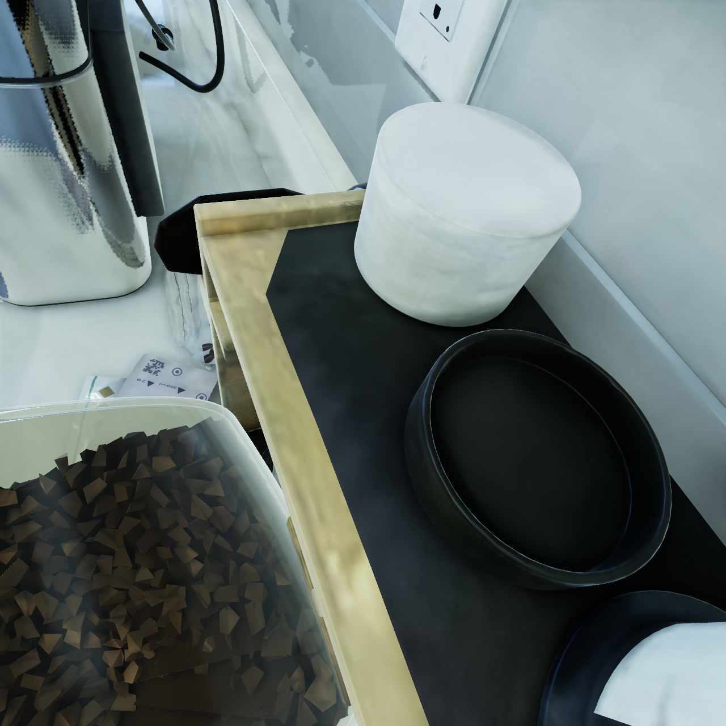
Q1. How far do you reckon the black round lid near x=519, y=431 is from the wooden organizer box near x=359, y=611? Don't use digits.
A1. sixty-five millimetres

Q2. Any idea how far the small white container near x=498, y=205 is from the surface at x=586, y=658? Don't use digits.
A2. one hundred thirteen millimetres

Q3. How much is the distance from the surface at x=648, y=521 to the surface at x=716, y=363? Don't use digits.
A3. sixty-six millimetres

